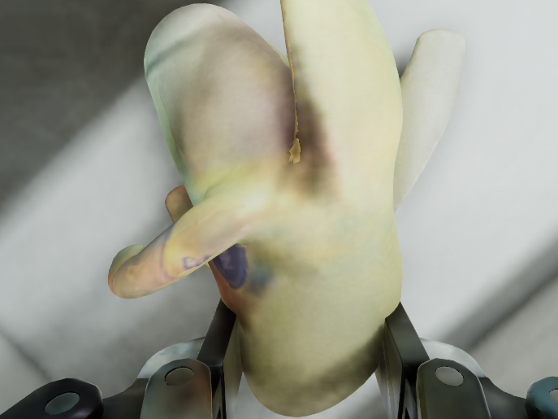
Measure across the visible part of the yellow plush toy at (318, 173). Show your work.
Actual size ≈ 8.0 cm
Opposite edges: (162, 129), (405, 198)
Size in pixels = √((405 − 162)² + (198 − 129)²) = 253 px
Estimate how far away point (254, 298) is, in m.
0.09
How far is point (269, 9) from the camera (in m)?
0.15
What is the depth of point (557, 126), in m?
0.15
